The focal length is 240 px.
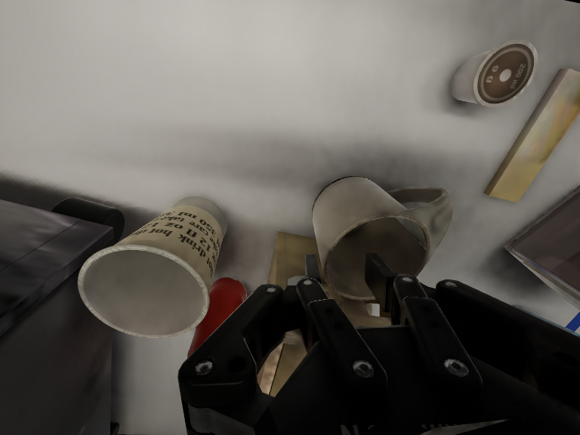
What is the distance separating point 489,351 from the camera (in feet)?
0.326

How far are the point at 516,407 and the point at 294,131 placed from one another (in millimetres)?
231

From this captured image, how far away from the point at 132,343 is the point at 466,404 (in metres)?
0.449

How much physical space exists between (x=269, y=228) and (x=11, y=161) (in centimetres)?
27.1

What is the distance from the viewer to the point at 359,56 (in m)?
0.215

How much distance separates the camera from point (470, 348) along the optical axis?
0.351 feet

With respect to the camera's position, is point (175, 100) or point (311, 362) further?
point (175, 100)

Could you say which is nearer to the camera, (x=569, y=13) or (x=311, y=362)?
(x=311, y=362)

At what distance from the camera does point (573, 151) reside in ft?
0.859

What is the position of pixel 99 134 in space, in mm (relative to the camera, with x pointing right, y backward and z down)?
(-186, -236, -82)

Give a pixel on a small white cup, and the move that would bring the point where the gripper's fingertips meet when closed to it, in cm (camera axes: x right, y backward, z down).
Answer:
(515, 59), offset (13.3, -1.1, -15.2)

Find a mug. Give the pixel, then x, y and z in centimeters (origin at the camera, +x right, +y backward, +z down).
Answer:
[390, 232], at (10.2, -24.6, 1.5)

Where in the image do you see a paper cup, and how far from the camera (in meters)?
[152,300], 0.215 meters

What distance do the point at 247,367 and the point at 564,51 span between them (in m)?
0.359

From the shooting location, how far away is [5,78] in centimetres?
21.3

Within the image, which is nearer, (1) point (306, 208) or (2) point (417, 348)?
(2) point (417, 348)

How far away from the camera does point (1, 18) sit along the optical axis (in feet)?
0.639

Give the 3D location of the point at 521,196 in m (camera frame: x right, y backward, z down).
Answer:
(0.263, -0.275, -0.024)

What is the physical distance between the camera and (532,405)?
0.063 m

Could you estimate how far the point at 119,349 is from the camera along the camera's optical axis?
37.7cm
